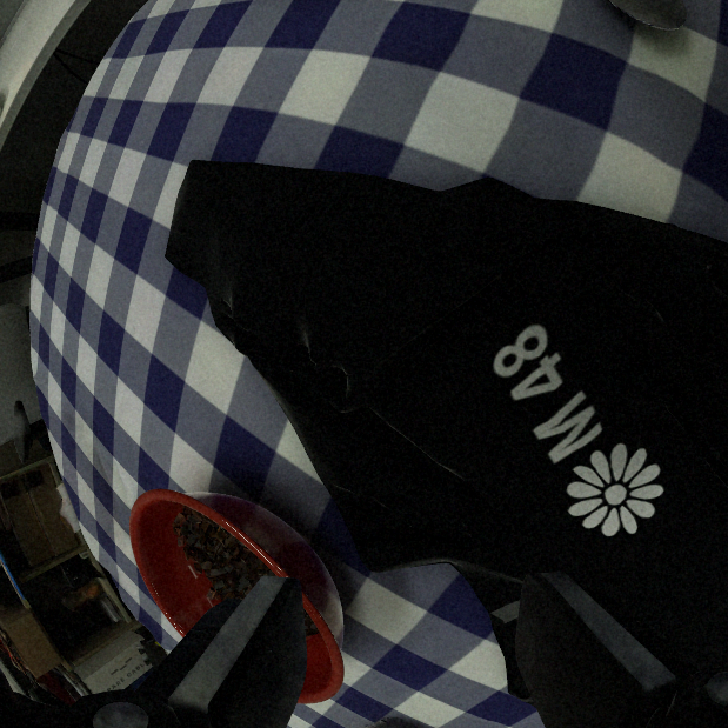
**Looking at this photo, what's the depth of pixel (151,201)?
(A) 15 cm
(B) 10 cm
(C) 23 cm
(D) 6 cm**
C

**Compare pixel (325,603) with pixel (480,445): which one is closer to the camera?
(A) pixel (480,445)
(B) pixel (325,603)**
A

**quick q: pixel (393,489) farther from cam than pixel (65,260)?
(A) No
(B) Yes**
A

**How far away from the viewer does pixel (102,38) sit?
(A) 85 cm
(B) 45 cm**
A

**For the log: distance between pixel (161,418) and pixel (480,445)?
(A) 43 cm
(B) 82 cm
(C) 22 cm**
C

